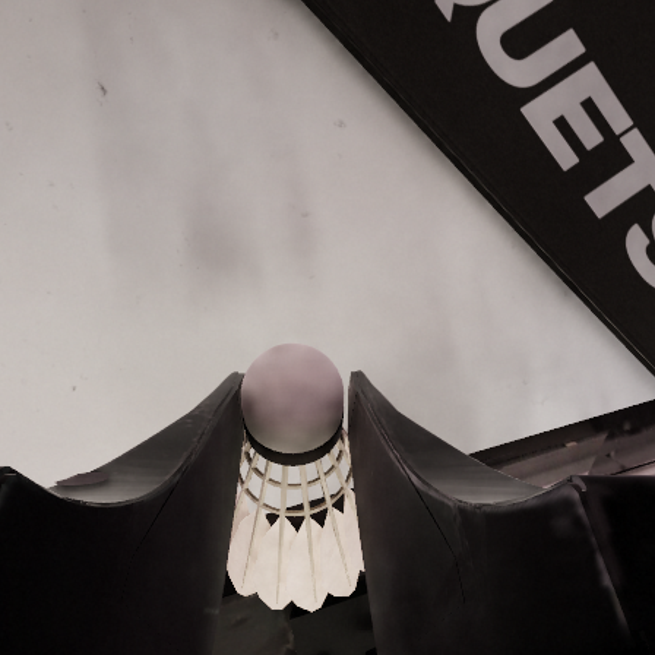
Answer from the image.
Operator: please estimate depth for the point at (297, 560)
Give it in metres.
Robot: 0.155 m.
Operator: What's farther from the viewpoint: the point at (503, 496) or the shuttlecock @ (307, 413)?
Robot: The shuttlecock @ (307, 413) sits farther back.
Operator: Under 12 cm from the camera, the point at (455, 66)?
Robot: No
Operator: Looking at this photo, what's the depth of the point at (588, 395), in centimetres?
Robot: Roughly 30.6 cm from the viewpoint.
